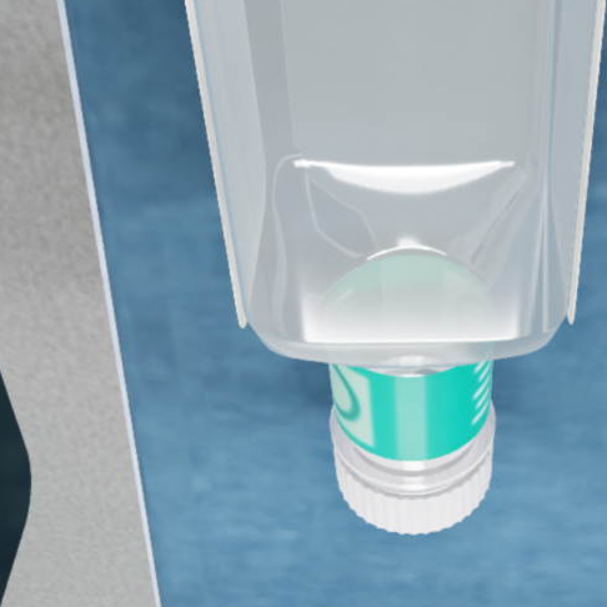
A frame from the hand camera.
Does the white cap seen at (396,505) lie farther from the camera than the clear bottle seen at (421,194)? Return a boolean.
true
Which is nearest the camera out of the point at (114,500) and the point at (350,572)?
Pretty sure it's the point at (350,572).
Report the point-to-point distance between the white cap seen at (396,505) and the point at (592,307).
They're about 69 millimetres apart.
whats closer to the camera the point at (592,307) or the point at (140,603)
The point at (592,307), by the look of it.
